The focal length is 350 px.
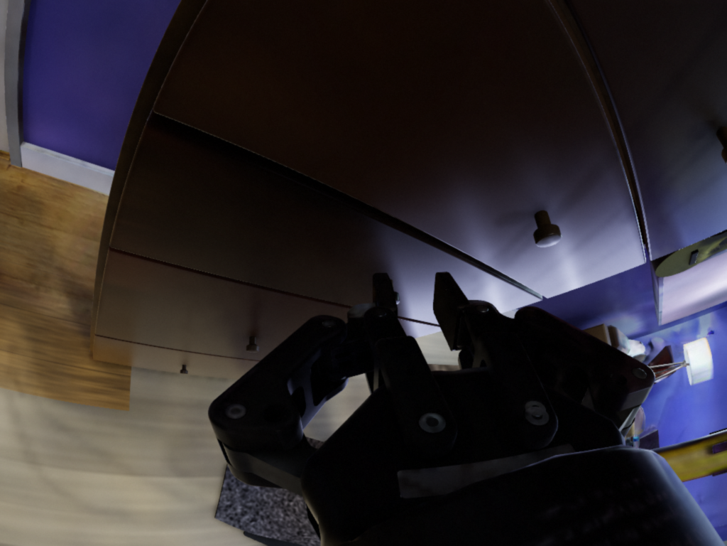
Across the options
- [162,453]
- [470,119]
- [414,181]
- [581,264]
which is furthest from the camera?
[162,453]

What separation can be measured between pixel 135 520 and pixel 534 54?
0.908 meters

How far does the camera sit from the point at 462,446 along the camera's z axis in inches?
2.80

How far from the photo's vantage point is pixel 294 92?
0.099 m

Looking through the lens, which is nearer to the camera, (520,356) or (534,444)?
(534,444)

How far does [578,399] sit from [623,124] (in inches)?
4.31

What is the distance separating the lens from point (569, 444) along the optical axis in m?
0.067

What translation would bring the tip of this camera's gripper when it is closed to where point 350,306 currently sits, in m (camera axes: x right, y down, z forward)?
(-0.034, 0.020, 0.133)

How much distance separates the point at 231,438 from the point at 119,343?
1.560ft

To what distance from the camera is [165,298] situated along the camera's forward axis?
25.8 cm

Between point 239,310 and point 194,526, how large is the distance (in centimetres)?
67.9

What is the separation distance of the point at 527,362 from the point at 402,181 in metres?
0.090

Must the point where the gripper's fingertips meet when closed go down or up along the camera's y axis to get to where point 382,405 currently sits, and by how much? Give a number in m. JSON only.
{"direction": "down", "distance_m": 0.025}

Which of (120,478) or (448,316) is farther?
(120,478)

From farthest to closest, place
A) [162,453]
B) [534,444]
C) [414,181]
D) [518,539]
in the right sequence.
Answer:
[162,453] > [414,181] > [534,444] > [518,539]

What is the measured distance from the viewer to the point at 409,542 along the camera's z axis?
36mm

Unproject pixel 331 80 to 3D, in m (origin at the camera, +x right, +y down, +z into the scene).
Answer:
(-0.010, -0.058, 0.096)

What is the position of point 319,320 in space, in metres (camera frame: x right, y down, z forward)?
(-0.015, 0.016, 0.120)

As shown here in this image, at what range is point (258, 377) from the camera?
9.2 centimetres

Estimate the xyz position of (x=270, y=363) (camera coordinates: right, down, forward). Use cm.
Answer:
(-2.7, 2.6, 9.7)

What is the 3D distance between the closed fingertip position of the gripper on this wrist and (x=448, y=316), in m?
0.030

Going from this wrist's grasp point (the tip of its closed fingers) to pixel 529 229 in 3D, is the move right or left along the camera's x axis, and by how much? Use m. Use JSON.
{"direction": "right", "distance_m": 0.074}

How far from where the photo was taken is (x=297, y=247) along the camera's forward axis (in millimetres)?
194

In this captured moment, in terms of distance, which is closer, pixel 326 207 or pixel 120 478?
pixel 326 207

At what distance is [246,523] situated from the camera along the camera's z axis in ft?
2.196

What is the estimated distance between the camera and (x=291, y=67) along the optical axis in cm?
9.0

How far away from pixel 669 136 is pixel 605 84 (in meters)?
0.057
